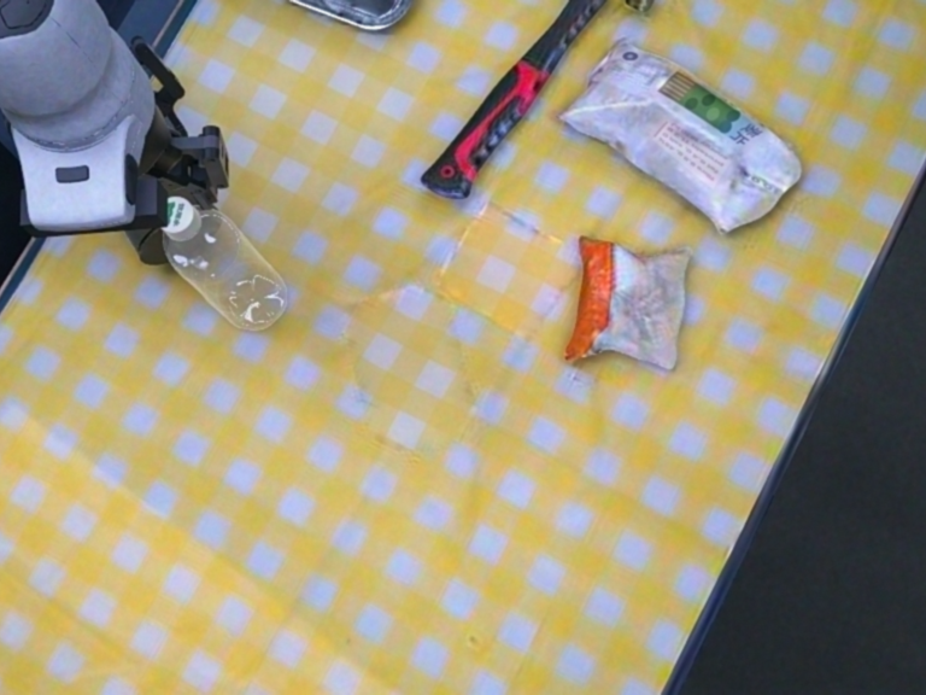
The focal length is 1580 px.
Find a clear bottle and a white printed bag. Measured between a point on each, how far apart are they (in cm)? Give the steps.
Clear bottle: at (216, 279), depth ≈ 129.4 cm
White printed bag: at (677, 136), depth ≈ 142.2 cm
Gap across the image ≈ 41.1 cm
Depth gap = 142.2 - 129.4 = 12.8 cm
Straight-line distance = √(gap across the image² + depth gap²) = √(41.1² + 12.8²) = 43.0 cm
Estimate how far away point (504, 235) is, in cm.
143.8
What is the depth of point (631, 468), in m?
1.373
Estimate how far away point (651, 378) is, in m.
1.394
